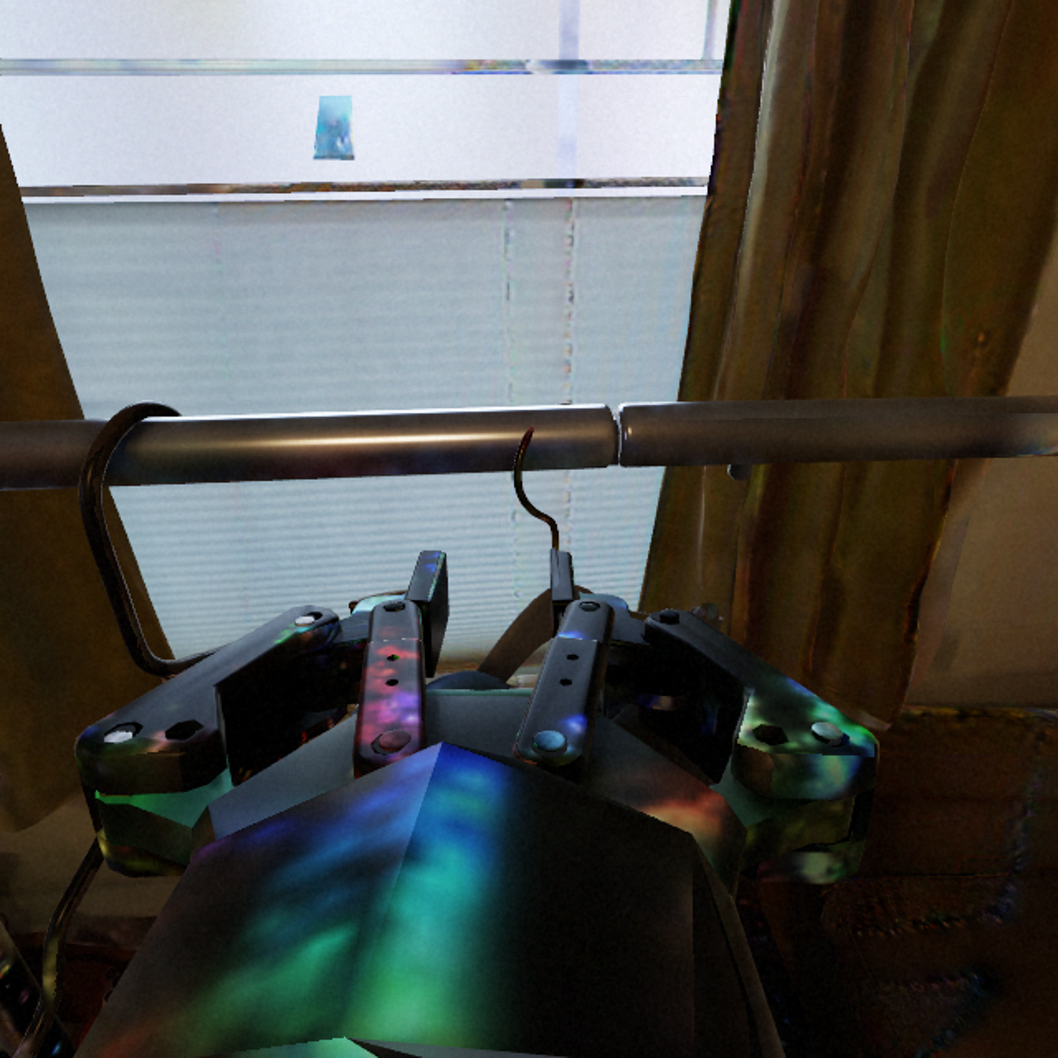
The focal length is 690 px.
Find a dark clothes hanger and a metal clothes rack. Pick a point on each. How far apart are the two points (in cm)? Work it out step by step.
Dark clothes hanger: at (100, 539), depth ~ 21.3 cm
Metal clothes rack: at (305, 435), depth ~ 22.2 cm
Offset across the image ~ 6.8 cm
Depth offset = 22.2 - 21.3 = 0.9 cm
Total distance = sqrt(offset across the image**2 + depth offset**2) = sqrt(6.8**2 + 0.9**2) = 6.9 cm
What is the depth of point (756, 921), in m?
1.306
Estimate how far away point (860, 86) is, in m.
0.875
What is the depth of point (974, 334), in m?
1.047
